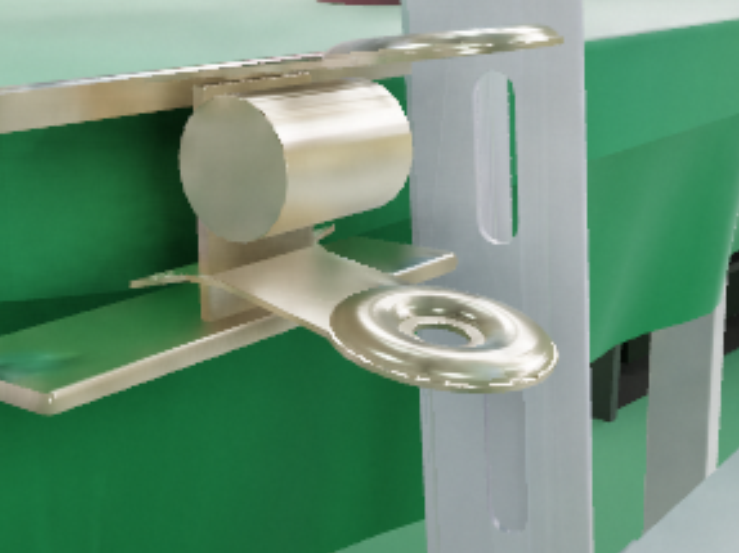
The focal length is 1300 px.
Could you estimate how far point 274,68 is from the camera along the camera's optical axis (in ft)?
0.465

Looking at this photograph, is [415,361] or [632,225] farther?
[632,225]

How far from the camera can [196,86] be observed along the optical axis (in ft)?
0.493

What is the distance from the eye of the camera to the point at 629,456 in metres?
2.094

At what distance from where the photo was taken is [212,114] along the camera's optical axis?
0.147m

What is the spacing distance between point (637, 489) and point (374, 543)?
0.428 m

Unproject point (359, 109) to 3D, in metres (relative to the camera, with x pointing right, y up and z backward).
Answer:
(-0.001, 0.020, -0.153)

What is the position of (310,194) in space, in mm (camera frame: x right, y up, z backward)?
(-7, 9, -146)

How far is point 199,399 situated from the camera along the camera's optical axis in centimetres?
19.6

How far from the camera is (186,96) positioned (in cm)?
15.3

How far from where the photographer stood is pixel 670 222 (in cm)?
34.3

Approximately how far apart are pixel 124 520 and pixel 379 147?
3.17 inches

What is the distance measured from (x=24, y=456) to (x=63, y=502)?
0.012m

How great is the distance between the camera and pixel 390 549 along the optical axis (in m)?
1.809

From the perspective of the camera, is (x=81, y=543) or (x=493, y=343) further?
(x=81, y=543)

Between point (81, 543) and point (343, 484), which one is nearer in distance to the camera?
point (81, 543)

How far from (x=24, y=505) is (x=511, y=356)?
0.274ft
